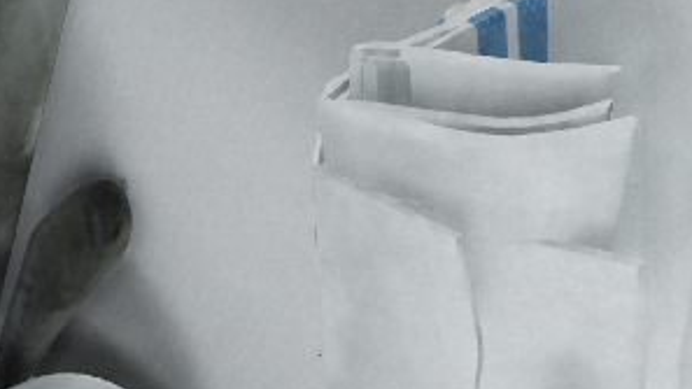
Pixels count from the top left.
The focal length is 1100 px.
**From where this photo was taken, how far away is the white towel near <576, 80>? Report lengths in inches. No need to be exact.**
6 inches

**From where this photo was taken, how far away is point <392, 110>? Report lengths in inches. No need to be exact.**
6 inches

**From where this photo was taken, how far away is point <355, 378>? Report lengths in inches. No need to be exact.**
7 inches

**From where this photo was taken, how far away is point <143, 266>? Report lengths in inches. No need to be exact.**
21 inches

**From where this photo was taken, how far away is point <544, 150>? Report lengths in inches. No need to be exact.**
5 inches

